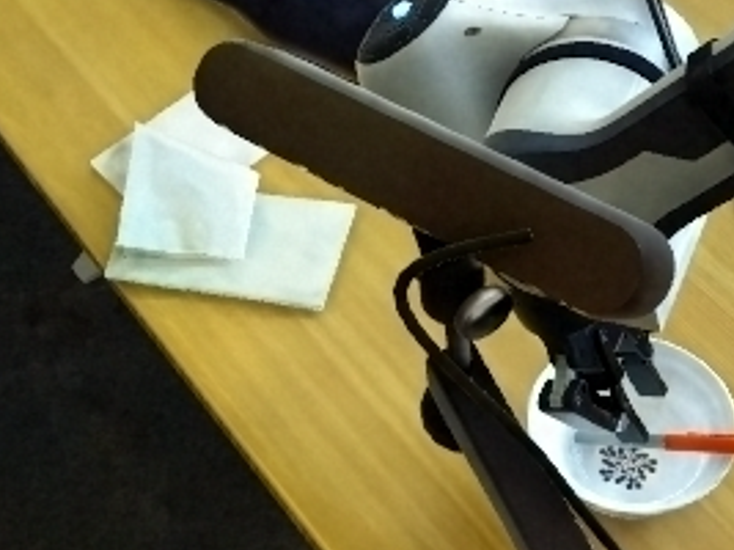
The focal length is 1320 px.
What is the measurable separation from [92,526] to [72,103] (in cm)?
75.9

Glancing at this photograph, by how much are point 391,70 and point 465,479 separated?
0.388 m

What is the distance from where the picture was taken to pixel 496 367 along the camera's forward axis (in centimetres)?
103.9

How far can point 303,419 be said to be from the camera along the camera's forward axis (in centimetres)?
102.8

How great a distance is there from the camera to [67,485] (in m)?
1.869

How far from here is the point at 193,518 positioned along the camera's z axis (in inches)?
71.47

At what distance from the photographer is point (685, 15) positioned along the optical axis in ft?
4.138

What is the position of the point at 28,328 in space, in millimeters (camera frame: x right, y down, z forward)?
(-523, 84, 2050)

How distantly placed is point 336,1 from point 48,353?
968mm

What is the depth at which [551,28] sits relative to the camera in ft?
2.228

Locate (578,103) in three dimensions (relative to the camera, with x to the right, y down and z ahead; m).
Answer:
(0.102, -0.082, 0.633)

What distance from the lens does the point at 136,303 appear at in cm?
111.6

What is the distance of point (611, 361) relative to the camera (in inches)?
33.34

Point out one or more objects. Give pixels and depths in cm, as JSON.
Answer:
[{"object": "paper towel", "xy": [169, 177], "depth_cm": 114.5}]
